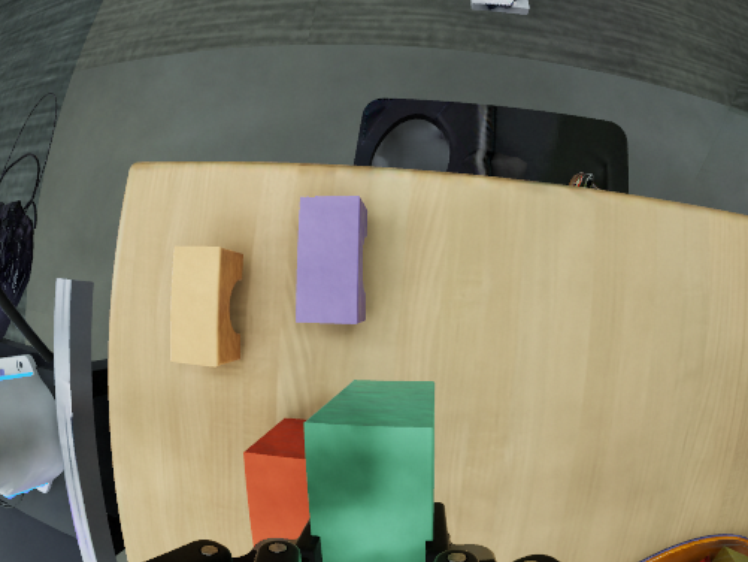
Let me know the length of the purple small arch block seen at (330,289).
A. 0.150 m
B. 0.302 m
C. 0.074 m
C

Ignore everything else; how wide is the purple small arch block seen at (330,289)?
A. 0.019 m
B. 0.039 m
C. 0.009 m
B

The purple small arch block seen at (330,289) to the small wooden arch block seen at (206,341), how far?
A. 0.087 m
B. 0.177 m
A

